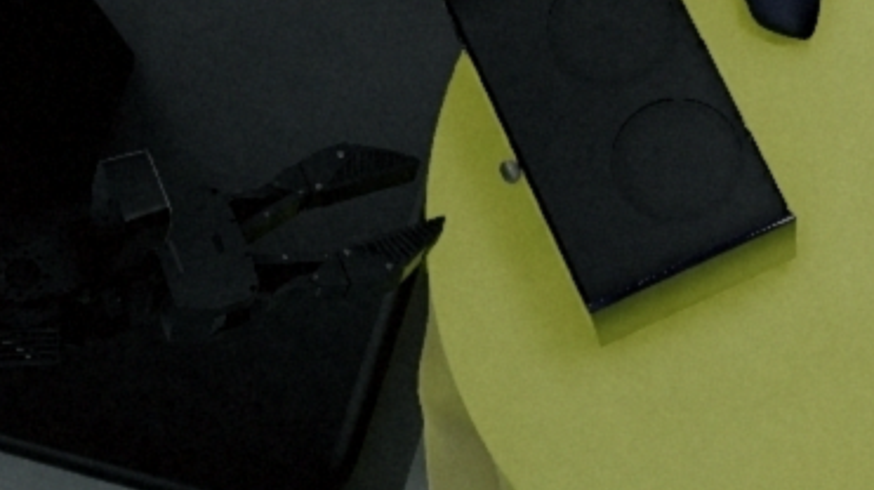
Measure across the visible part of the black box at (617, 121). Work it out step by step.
Actual span ≈ 15.6 cm
Opposite edges: (504, 180), (718, 70)
Span in pixels = √((718 − 504)² + (180 − 70)²) = 241 px
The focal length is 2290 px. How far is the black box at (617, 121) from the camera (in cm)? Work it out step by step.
Distance = focal length × actual span / span in pixels = 2290 × 15.6 / 241 = 148.2 cm
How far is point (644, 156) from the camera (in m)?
1.46
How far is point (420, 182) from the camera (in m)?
1.95
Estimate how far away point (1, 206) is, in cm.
197.8
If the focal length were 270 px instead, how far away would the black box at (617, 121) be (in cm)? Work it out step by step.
Distance = focal length × actual span / span in pixels = 270 × 15.6 / 241 = 17.5 cm
